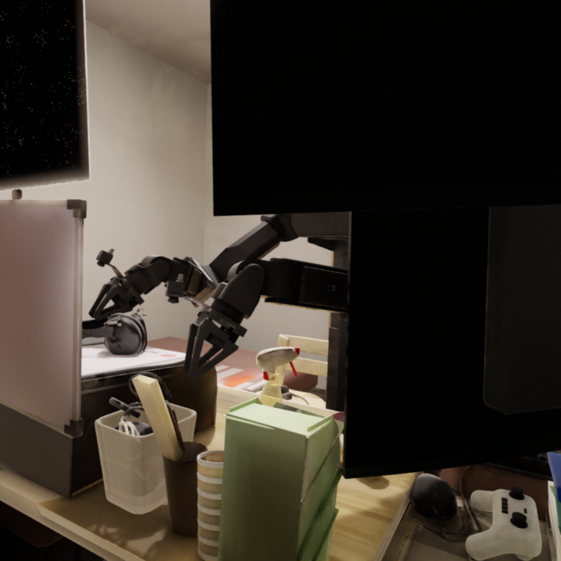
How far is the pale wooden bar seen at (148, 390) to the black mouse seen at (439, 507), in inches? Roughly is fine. about 19in
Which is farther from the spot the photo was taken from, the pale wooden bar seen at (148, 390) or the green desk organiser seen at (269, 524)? the pale wooden bar
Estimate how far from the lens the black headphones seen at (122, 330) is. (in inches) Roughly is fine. about 33in
